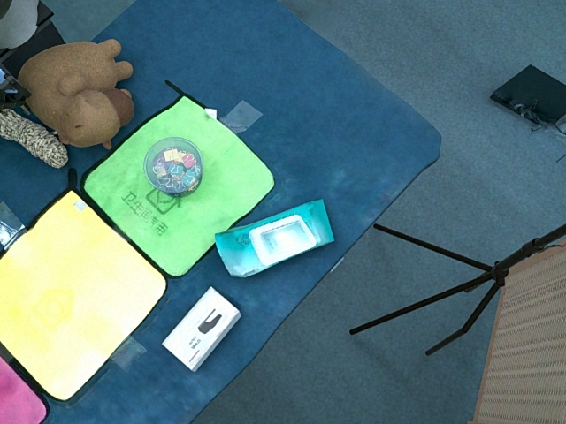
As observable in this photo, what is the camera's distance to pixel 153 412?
1017mm

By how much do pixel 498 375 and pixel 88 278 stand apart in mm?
1124

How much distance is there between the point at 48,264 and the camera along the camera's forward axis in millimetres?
1092

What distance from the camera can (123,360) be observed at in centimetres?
104.3

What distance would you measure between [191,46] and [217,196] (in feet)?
1.135

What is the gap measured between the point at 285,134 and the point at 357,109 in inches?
6.27

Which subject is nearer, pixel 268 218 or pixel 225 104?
pixel 268 218

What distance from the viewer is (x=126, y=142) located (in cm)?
116.5

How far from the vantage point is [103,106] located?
3.548ft

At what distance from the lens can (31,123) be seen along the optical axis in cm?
114.3

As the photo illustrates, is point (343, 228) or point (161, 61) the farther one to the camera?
point (161, 61)

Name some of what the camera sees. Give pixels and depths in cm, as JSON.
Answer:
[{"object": "rope", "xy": [9, 127], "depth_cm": 114.1}, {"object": "teal wet wipes pack", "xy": [308, 222], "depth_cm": 108.1}, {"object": "black flat box", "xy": [525, 88], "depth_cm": 199.2}, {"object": "brown plush toy", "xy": [67, 105], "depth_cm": 107.8}, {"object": "small white box", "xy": [210, 332], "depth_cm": 100.4}, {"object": "yellow cloth", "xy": [75, 256], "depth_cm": 109.6}]

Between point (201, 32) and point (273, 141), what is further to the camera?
point (201, 32)

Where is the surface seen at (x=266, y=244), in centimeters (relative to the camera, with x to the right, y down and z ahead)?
(-3.0, 6.0, 106.6)

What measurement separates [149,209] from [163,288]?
158 millimetres

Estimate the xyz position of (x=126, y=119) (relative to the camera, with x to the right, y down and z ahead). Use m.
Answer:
(-0.303, -0.180, 1.123)

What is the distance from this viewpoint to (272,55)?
122.7cm

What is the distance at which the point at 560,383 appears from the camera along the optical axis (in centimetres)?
121.3
